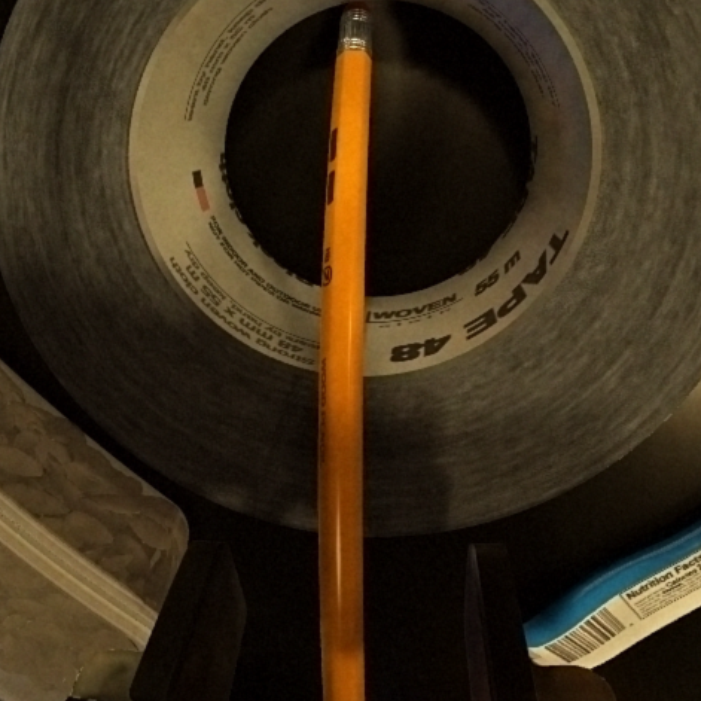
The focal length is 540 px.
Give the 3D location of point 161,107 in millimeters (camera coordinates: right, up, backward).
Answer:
(-36, 45, -91)

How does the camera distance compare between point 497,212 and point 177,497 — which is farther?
point 177,497

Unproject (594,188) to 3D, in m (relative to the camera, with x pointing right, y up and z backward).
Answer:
(0.039, 0.027, -0.080)

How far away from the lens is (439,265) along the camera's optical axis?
0.14 m

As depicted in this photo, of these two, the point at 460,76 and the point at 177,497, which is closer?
the point at 460,76

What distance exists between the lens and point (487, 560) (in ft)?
0.28

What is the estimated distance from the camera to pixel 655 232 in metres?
0.08

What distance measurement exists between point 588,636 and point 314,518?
0.402 ft

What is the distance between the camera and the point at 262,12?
99mm

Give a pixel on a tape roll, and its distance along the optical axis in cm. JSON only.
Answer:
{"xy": [148, 0], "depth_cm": 7.7}

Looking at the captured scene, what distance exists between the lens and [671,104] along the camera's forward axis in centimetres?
7.3

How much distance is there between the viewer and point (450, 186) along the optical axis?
0.13m

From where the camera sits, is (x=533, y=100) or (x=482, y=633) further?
(x=533, y=100)

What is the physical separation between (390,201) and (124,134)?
6.9 centimetres

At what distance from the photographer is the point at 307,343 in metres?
0.11

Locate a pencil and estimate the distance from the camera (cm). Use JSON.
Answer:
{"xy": [337, 276], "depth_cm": 9.6}

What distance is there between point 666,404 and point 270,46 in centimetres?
12.3

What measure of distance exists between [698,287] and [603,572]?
0.389 feet

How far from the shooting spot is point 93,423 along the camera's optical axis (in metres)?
0.17
